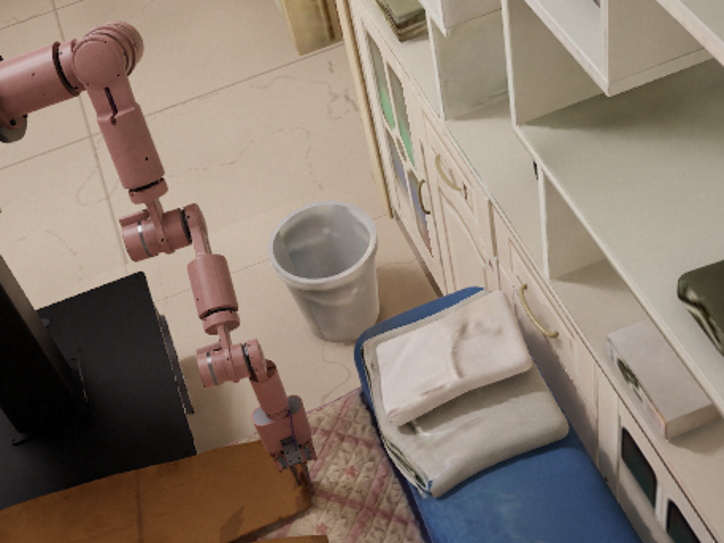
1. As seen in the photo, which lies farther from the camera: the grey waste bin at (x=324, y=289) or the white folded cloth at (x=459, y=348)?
grey waste bin
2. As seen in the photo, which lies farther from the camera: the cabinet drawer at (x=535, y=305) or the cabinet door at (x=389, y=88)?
cabinet door
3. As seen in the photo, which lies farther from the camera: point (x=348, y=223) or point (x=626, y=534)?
point (x=348, y=223)
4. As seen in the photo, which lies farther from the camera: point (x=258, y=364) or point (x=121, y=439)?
point (x=121, y=439)
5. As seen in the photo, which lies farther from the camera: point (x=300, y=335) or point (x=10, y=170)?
point (x=10, y=170)
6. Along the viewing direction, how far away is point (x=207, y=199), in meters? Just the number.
3.20
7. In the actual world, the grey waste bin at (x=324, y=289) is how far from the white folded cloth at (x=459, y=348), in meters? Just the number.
0.78
